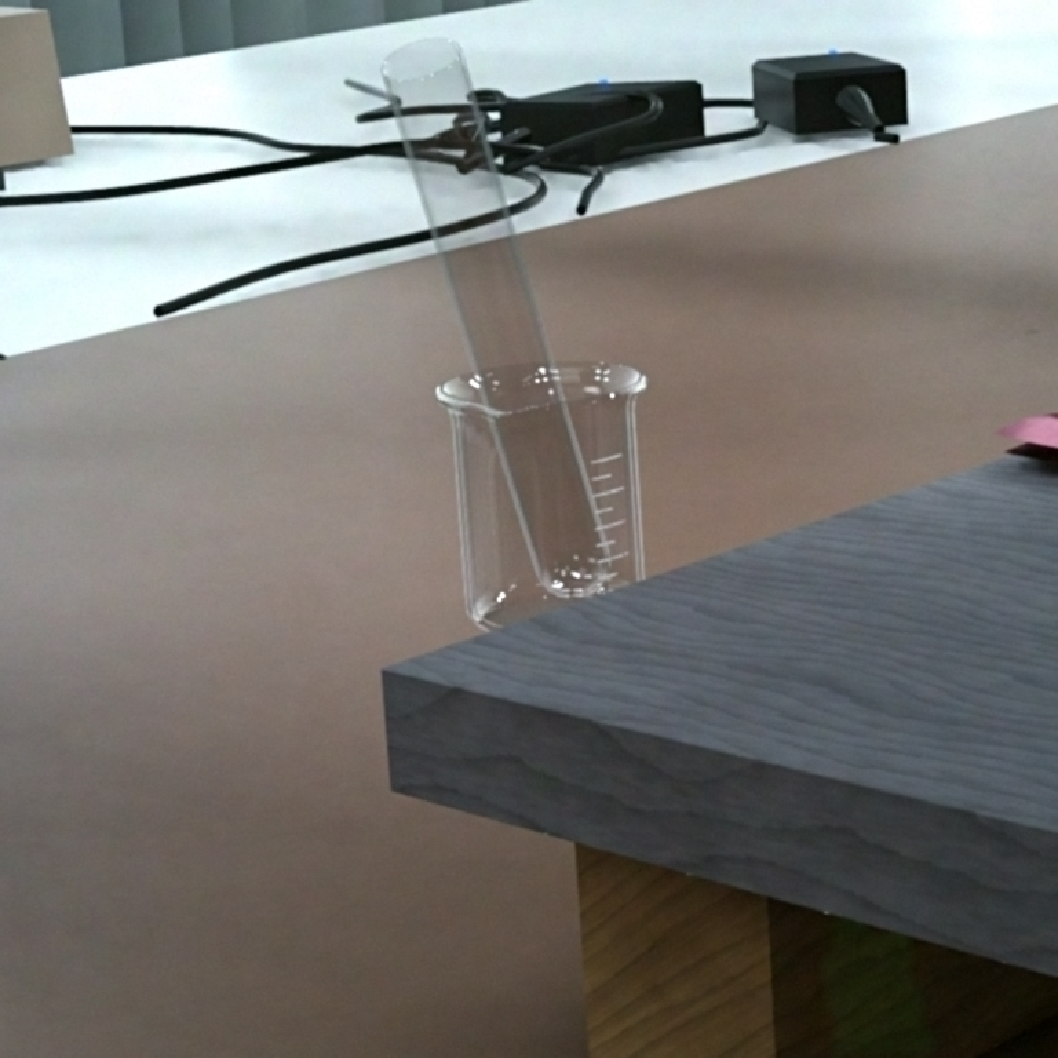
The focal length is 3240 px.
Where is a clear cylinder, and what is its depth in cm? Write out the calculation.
Position in the image: (500, 280)
Edges: (432, 237), (510, 214)
Size in pixels = √((510 - 432)² + (237 - 214)²) = 81 px
Actual size ≈ 1.8 cm
Distance = focal length · actual size / size in pixels = 3240 · 1.8 / 81 = 72.0 cm
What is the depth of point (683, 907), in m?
0.489
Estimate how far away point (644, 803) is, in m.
0.461
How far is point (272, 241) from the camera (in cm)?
139.6
